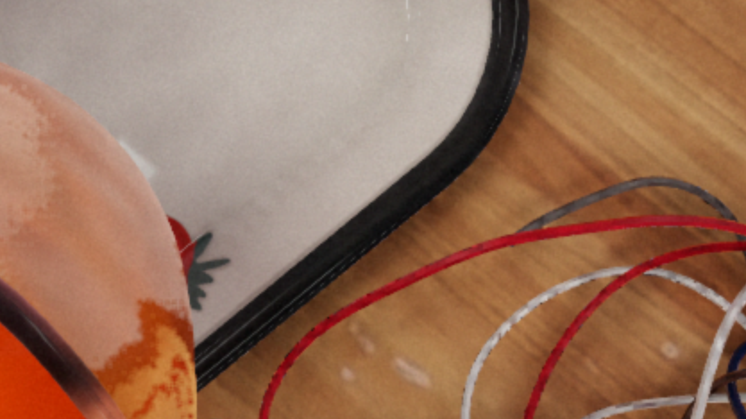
Compute the lateral displacement of the grey cable at pixel (648,181) from the center of the fingertips. (in centimetres) A rough figure will do.
9 centimetres right
How far does the arm still need to advance before the fingertips are even with the grey cable at pixel (648,181)? (in centimetres) A rough figure will do.
10 centimetres
In which direction and by how much should the end effector translate sideways to align with the white cable at pixel (494,335)? (in centimetres) A rough figure will do.
6 centimetres right
How far in front of the tool tip does the white cable at pixel (494,335) sit along the gripper's axis, ignoring sideways offset? (in centimetres) A rough figure will do.
9 centimetres
